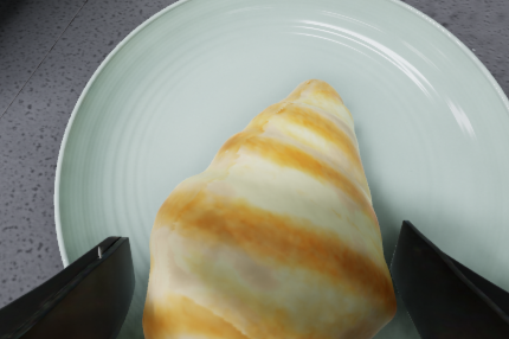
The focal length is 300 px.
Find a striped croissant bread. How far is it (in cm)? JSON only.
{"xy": [292, 311], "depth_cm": 7.5}
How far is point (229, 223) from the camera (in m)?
0.084
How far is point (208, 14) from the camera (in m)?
0.172
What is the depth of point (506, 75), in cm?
16.3
